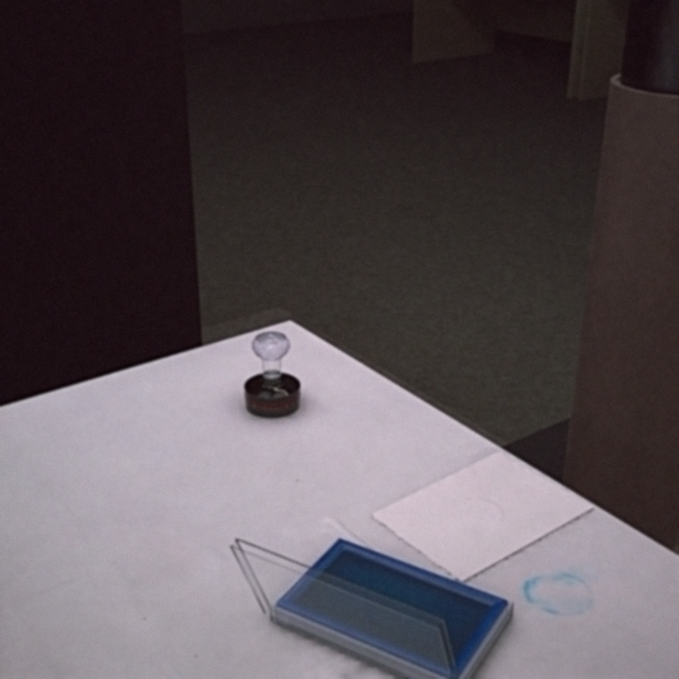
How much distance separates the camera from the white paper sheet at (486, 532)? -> Its depth is about 752 mm.
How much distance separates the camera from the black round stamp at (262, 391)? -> Its depth is about 906 mm.
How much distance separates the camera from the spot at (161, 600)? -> Its depth is about 683 mm.
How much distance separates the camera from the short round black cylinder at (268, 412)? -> Its depth is about 904 mm.
